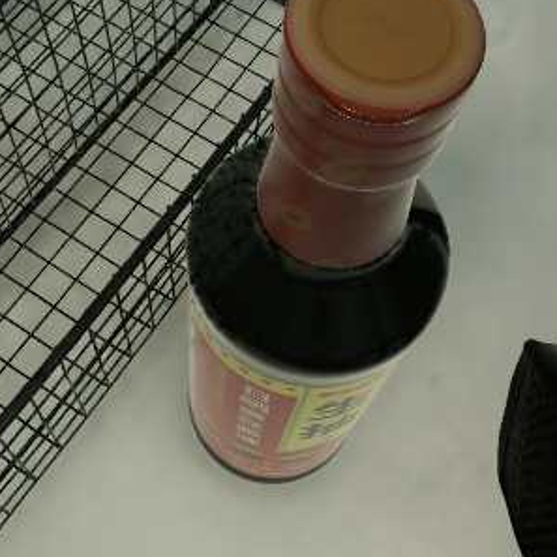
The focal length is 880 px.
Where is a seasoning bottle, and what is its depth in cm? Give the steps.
Position in the image: (310, 314)
Edge pixels: (197, 197), (447, 237)
Size in the image = √((447 − 197)² + (237 − 197)²) = 253 px
Physical size ≈ 5.9 cm
Depth = focal length × physical size ÷ size in the image = 880 × 5.9 ÷ 253 = 20.5 cm
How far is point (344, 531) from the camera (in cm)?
33.1
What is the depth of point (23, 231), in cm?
38.0
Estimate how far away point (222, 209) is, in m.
0.20
